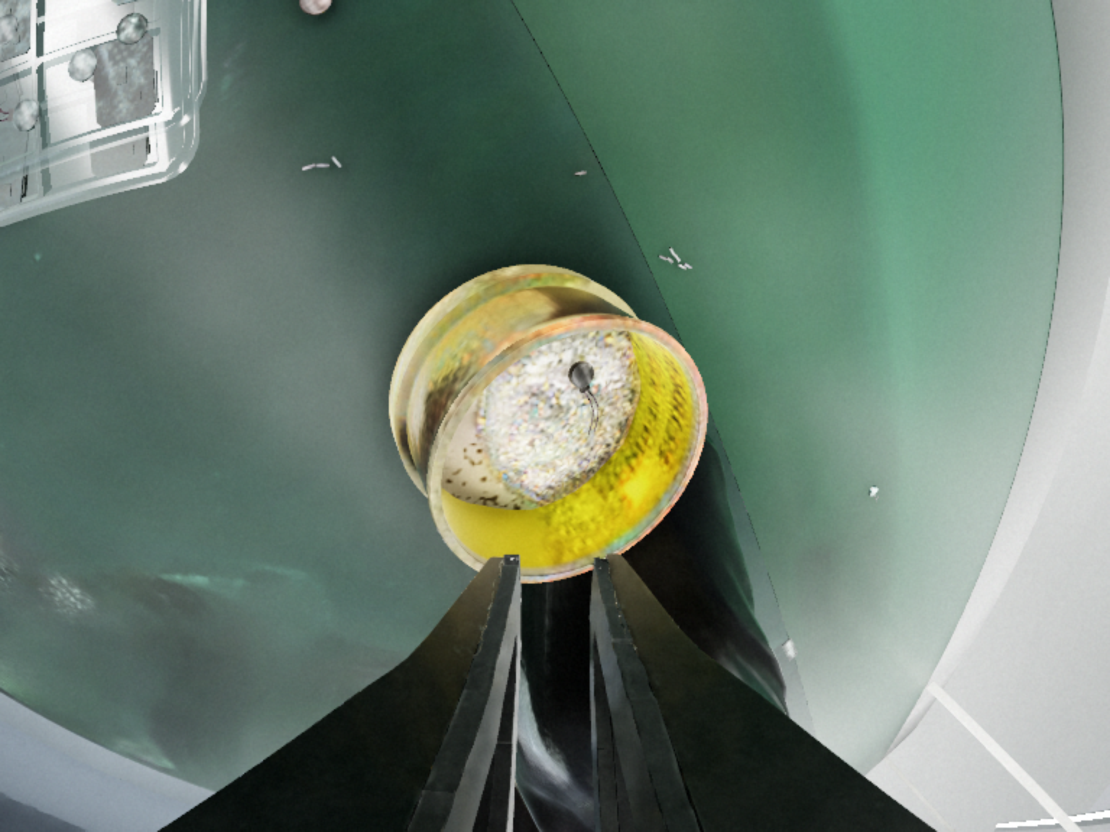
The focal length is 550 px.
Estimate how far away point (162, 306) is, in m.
0.115
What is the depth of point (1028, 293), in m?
0.339
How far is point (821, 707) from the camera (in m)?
0.609
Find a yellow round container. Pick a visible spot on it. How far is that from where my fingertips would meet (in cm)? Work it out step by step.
Where the fingertips would meet: pixel (556, 583), depth ≈ 9.4 cm
Yellow round container: pixel (547, 535), depth ≈ 17.1 cm
Forward = object depth - fingertip depth = 17.1 - 9.4 = 7.7 cm
Right of the fingertips ≈ -0.3 cm
Down from the fingertips ≈ 0.8 cm
Total distance = √(forward² + right² + down²) = √(7.7² + (-0.3)² + 0.8²) = 7.7 cm
